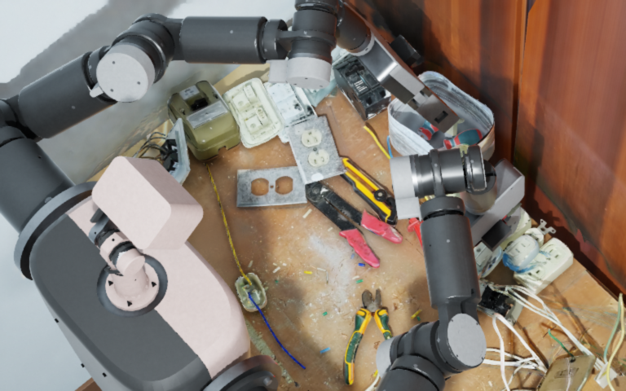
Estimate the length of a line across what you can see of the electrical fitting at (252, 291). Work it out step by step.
True size ≈ 4.3 cm
Edge pixels: (239, 297), (263, 287)
Size in pixels = √((263 - 239)² + (297 - 287)²) = 26 px
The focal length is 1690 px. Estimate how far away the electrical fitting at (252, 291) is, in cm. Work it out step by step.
Distance = focal length · true size / size in pixels = 1690 · 4.3 / 26 = 279.5 cm
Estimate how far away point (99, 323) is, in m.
2.130
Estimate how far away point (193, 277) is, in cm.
214.9
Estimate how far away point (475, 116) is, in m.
2.792
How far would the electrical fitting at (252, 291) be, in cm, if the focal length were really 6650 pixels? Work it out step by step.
Distance = focal length · true size / size in pixels = 6650 · 4.3 / 26 = 1099.8 cm
